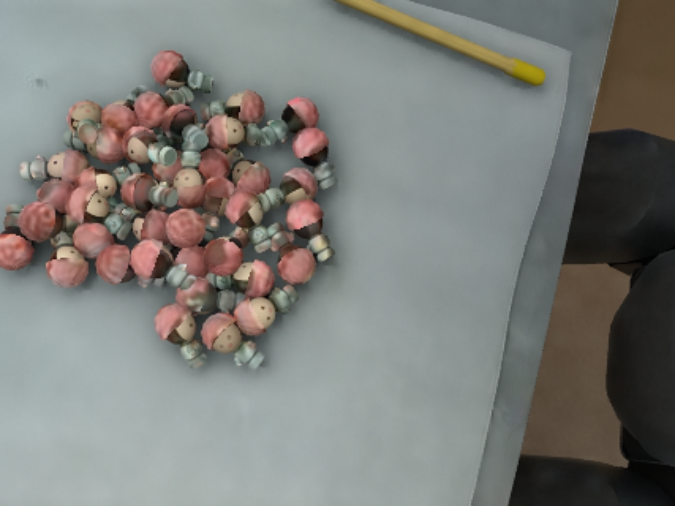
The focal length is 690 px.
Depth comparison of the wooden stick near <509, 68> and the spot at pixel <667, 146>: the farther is the spot at pixel <667, 146>.
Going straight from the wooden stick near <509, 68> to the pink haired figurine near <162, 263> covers 22cm.
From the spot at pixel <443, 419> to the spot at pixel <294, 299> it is 9cm.
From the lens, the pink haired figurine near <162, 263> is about 33cm away.
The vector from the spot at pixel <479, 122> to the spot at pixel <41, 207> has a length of 23cm.
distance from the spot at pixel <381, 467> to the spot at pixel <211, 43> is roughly 24cm
